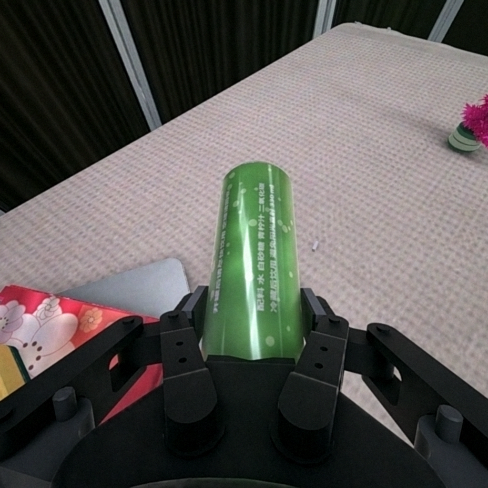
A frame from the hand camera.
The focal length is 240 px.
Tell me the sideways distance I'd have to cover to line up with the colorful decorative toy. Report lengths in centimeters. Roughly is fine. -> right by 28
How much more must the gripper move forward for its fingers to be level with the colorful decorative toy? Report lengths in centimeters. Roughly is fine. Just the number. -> 21
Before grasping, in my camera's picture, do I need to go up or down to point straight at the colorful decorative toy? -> up
